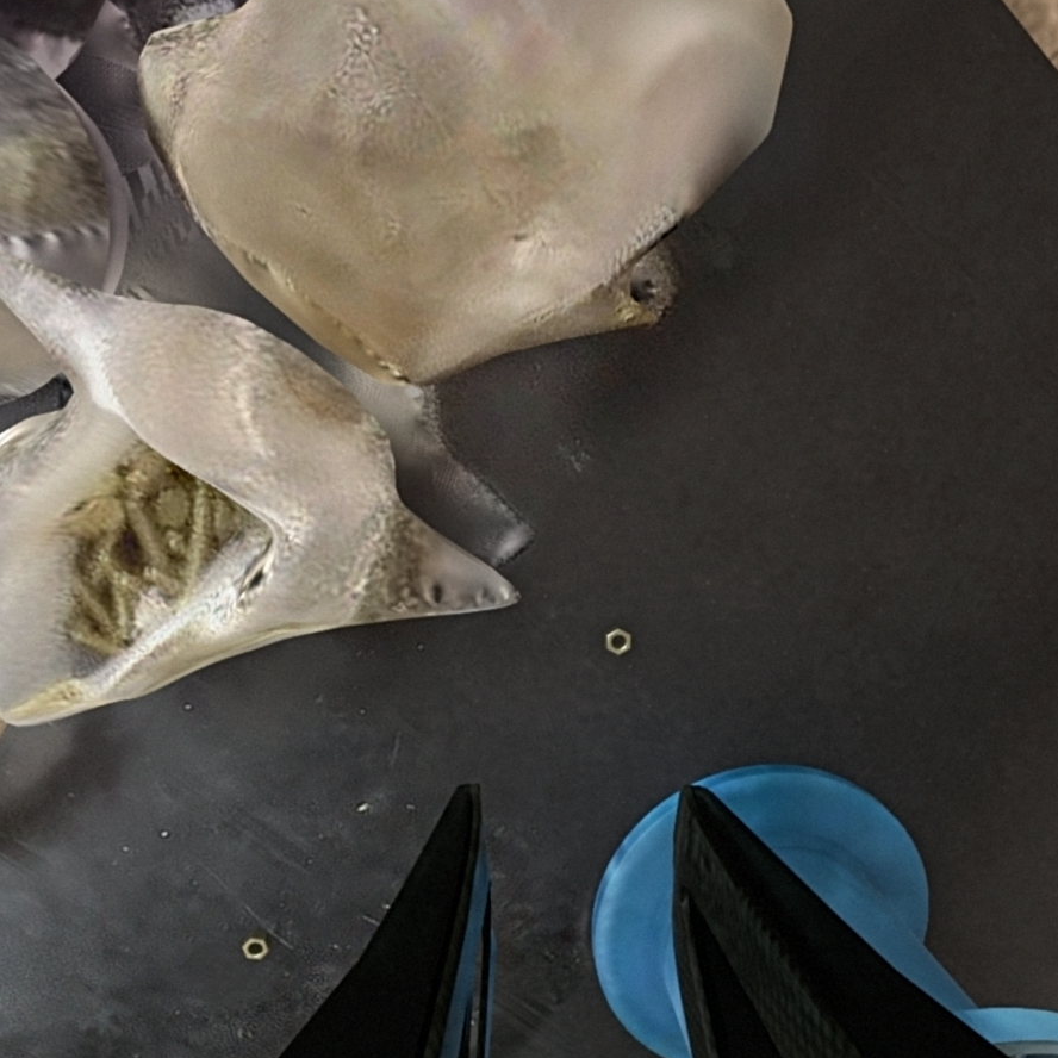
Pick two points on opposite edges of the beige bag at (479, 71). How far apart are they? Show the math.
Real size ≈ 14.9 cm
Edge pixels: (137, 71), (783, 71)
Apparent size = 783 − 137 = 646 px
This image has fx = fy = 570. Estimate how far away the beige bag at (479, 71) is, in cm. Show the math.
Distance from the camera = focal length × real size / apparent size = 570 × 14.9 / 646 = 13.1 cm
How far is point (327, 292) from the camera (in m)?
0.14
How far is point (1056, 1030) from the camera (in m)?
0.11
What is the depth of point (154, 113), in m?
0.14
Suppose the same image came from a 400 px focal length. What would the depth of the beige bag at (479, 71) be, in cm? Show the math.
Distance from the camera = focal length × real size / apparent size = 400 × 14.9 / 646 = 9.2 cm
